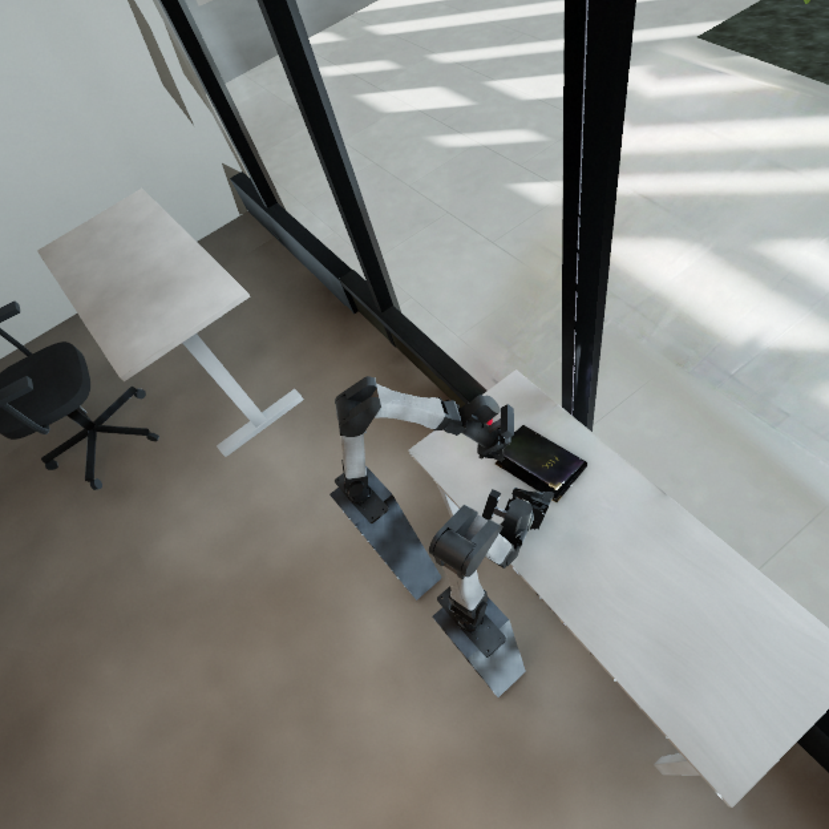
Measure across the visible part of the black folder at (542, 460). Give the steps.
Physical size ≈ 15.1 cm
Endpoints: (528, 484), (554, 442)
Apparent size = √((554 - 528)² + (484 - 442)²) = 49 px
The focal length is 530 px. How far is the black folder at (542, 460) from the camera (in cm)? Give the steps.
Depth = focal length · physical size / apparent size = 530 · 15.1 / 49 = 163.3 cm
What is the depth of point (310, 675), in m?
2.121
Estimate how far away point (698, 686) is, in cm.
121.1
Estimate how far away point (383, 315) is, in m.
2.680
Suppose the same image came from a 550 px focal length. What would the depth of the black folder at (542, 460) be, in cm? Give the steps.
Depth = focal length · physical size / apparent size = 550 · 15.1 / 49 = 169.5 cm
